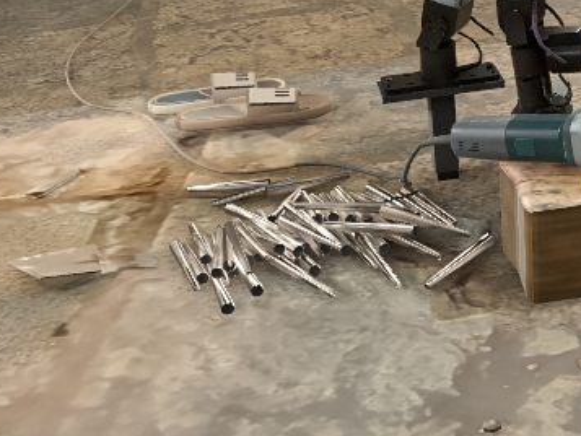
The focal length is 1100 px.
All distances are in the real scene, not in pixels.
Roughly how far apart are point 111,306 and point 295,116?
756mm

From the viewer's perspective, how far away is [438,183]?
1934mm

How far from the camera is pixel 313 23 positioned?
2.908 metres

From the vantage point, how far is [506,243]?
1645 millimetres

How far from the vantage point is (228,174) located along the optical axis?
6.889ft

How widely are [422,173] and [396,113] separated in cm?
32.4

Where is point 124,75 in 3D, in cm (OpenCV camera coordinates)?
(-41.1, -35.3, 274.4)

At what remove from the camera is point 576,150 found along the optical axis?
1.478 metres

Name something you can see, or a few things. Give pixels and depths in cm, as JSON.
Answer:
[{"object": "steel tube", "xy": [461, 259], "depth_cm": 164.2}, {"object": "beige slipper", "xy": [266, 100], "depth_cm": 230.3}]

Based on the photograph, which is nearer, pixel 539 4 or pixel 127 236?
pixel 539 4

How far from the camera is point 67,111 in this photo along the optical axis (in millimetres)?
2574

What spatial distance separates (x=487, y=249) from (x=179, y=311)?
48.1 centimetres

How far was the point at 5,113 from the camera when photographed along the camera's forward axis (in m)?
2.624

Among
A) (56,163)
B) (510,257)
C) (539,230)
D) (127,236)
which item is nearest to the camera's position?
(539,230)

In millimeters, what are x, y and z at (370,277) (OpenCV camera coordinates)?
(121, 90, 1660)

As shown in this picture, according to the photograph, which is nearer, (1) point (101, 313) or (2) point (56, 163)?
(1) point (101, 313)

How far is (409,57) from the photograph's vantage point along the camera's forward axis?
2574 millimetres

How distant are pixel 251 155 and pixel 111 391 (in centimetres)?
79.4
